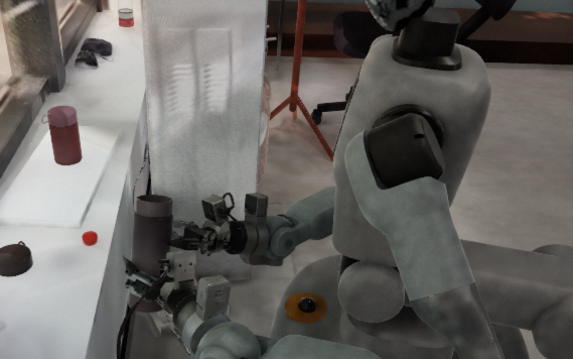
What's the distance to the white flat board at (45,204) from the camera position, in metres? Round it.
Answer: 1.2m
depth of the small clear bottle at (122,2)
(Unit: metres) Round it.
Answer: 2.3m
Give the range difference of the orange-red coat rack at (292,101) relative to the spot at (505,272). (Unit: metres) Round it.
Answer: 1.3m
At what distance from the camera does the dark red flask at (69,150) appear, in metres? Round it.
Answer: 1.4m
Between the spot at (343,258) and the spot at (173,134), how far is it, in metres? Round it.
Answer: 0.5m
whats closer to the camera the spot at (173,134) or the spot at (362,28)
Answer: the spot at (173,134)
